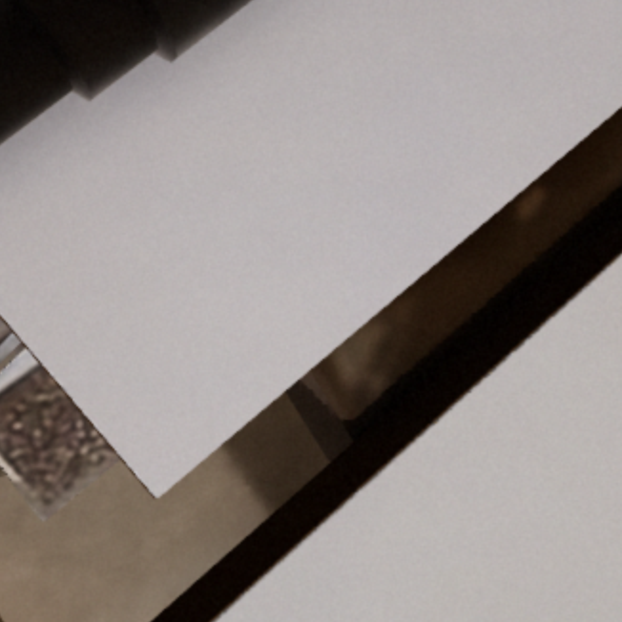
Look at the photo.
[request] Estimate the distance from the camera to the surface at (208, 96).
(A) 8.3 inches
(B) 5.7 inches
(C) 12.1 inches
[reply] (B) 5.7 inches
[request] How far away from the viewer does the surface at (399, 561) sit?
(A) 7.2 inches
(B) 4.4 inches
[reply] (A) 7.2 inches
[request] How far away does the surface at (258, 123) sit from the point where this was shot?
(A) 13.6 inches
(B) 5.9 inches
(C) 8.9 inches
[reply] (B) 5.9 inches
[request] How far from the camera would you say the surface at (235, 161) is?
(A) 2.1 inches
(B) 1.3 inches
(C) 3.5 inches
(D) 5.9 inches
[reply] (D) 5.9 inches
